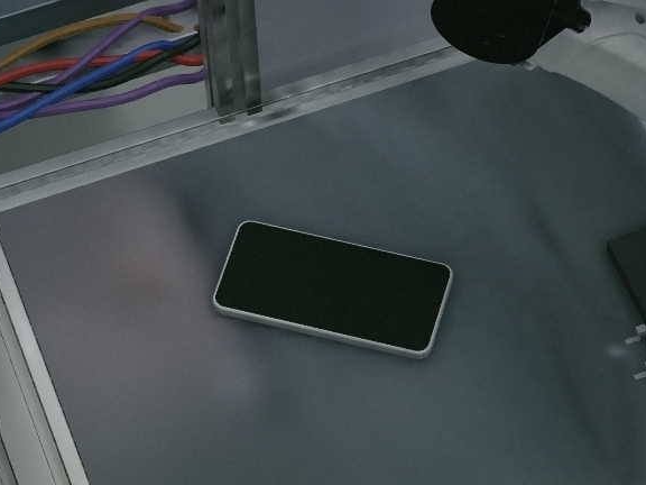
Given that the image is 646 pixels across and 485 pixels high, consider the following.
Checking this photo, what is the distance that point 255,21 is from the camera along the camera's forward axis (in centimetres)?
181.6

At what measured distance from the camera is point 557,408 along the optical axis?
175.6 cm

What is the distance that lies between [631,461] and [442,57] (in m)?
0.330

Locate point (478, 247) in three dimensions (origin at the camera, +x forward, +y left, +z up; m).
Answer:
(1.821, -0.098, -0.003)

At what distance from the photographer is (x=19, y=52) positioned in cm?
191.0

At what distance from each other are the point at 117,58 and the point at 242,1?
144 millimetres

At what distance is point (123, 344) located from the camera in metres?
1.789

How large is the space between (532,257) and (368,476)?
186 mm

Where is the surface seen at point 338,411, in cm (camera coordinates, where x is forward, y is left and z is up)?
(175.8, -0.9, -10.3)

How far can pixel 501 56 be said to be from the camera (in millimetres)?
1611

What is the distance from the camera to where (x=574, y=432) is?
1746 mm

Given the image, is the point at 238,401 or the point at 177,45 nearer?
the point at 238,401

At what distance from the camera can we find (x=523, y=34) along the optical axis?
158.7cm

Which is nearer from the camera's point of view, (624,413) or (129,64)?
(624,413)

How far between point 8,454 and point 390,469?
0.759 feet

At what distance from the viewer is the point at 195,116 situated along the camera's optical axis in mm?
1885

